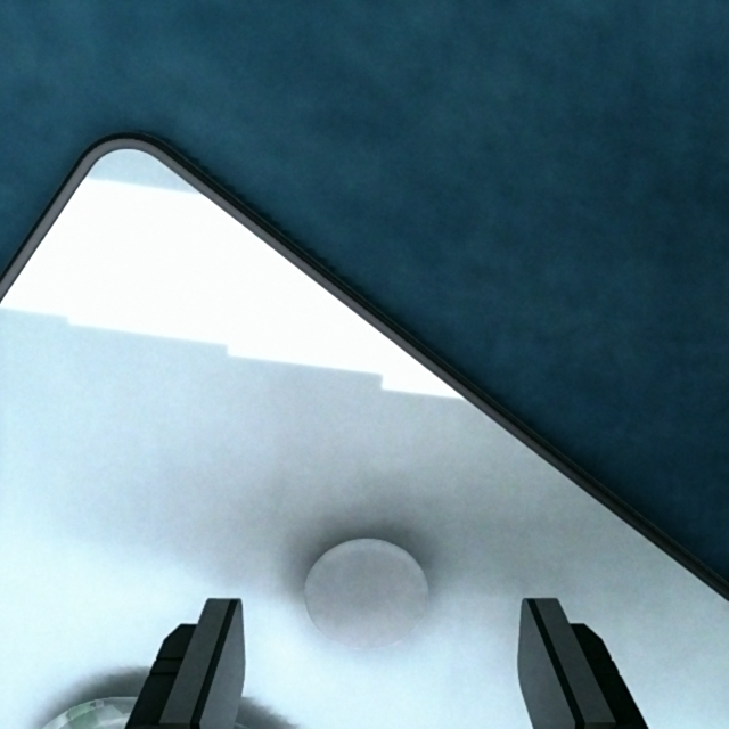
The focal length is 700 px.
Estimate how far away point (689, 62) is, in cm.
14.6
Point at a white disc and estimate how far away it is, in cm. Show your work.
Pixel: (367, 590)
Opposite edges: (304, 594), (428, 594)
Span in pixels = 428 - 304 = 124 px
Actual span ≈ 2.9 cm
Depth = focal length · actual span / span in pixels = 700 · 2.9 / 124 = 16.4 cm
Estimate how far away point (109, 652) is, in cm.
18.0
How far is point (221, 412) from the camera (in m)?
0.162
